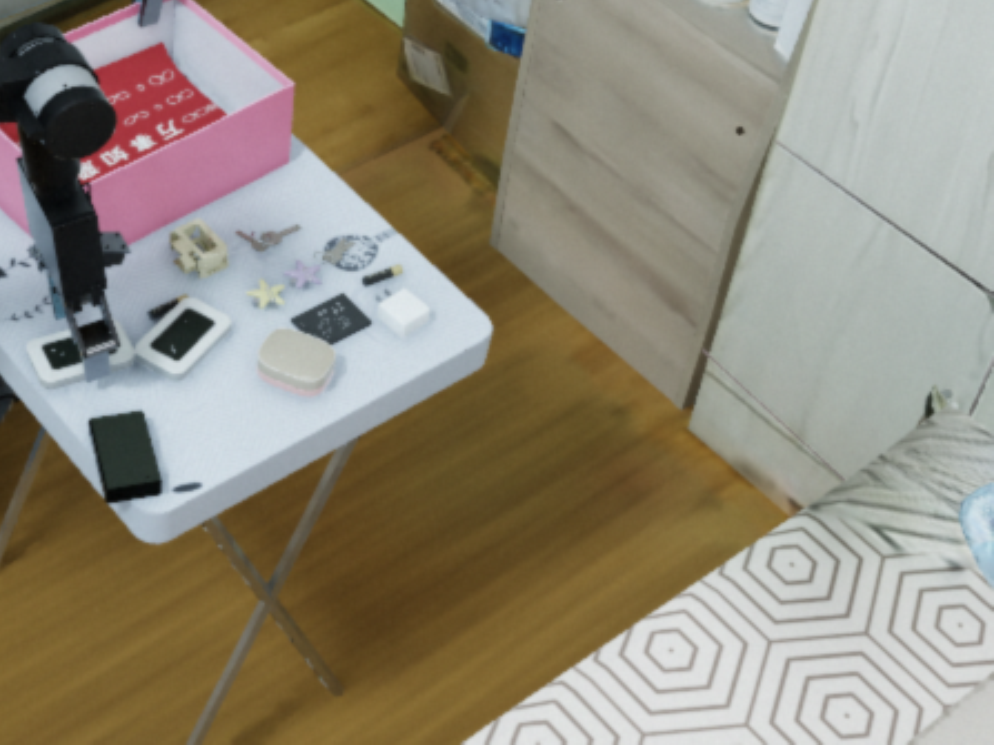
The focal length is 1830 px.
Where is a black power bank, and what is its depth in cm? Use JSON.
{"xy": [132, 470], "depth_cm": 161.4}
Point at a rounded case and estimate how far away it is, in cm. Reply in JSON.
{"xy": [296, 361], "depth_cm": 171.5}
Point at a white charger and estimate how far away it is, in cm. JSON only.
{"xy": [396, 312], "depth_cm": 178.3}
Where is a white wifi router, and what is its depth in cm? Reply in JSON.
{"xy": [183, 354], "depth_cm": 172.1}
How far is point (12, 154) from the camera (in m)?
1.768
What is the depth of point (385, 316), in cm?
179.0
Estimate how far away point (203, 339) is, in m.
1.737
